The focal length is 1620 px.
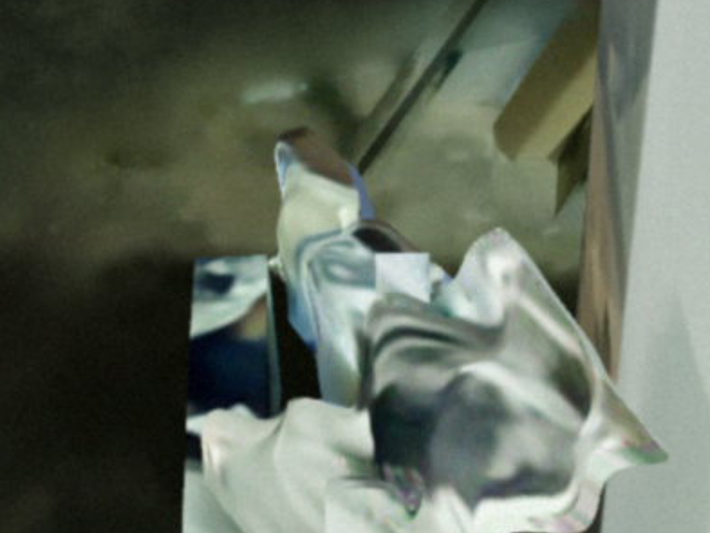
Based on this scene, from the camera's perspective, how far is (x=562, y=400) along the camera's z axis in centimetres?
34.2

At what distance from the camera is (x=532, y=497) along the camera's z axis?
0.33m

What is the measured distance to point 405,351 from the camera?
0.35 metres

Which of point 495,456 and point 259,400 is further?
point 259,400

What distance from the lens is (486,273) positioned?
1.175 feet

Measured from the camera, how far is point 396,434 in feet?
1.13

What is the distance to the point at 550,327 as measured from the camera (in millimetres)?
344

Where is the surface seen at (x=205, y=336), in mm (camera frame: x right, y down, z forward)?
(-39, 19, 427)

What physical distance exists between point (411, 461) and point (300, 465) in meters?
0.03

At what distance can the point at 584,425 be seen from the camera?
0.34 metres

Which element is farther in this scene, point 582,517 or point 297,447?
point 297,447

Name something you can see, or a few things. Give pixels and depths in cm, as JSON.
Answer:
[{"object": "crumpled wrapping", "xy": [438, 416], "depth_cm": 34.1}]

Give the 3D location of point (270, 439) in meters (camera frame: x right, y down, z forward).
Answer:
(-0.019, 0.040, 0.370)

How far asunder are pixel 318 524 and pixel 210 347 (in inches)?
3.07

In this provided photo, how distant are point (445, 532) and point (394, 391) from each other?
0.03m

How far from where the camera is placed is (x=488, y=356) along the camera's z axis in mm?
352

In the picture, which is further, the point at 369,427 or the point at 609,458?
the point at 369,427

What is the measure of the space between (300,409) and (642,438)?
8.0 cm
